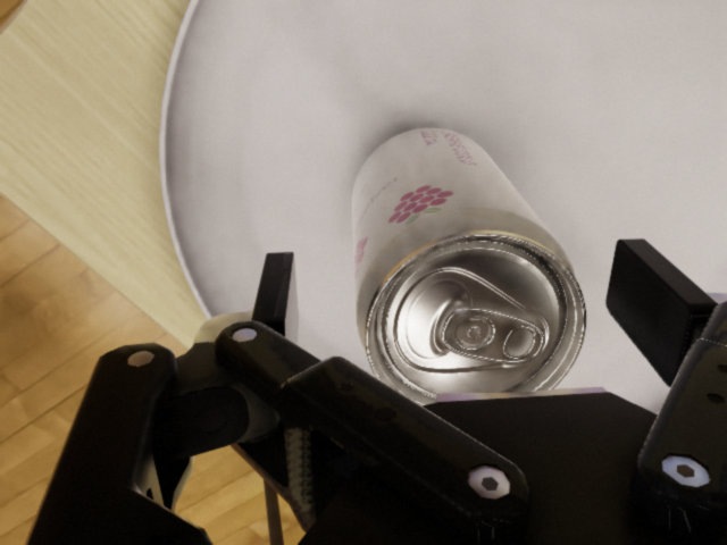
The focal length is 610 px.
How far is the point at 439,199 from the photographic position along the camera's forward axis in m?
0.154

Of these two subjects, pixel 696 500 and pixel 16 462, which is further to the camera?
pixel 16 462

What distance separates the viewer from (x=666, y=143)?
23.6 cm

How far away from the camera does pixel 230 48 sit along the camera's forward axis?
21.4 cm

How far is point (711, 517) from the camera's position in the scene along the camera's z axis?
2.90 inches

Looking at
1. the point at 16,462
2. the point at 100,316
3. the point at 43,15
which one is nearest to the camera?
the point at 43,15

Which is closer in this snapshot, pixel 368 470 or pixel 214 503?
pixel 368 470

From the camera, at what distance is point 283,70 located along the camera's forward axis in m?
0.221

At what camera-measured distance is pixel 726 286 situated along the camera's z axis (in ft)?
0.866

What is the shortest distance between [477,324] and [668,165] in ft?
0.463

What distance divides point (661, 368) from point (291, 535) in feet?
4.375

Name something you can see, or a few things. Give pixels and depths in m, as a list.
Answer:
- white soda can [452, 237]: 0.136 m

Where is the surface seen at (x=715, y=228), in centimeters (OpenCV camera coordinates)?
(14.7, -1.8, 25.3)

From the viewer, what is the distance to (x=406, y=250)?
0.143m

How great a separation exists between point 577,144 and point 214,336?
0.553ft

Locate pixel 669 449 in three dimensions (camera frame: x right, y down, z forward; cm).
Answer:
(4.1, 2.4, 8.1)

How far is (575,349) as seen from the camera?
150 mm

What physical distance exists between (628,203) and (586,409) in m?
0.169
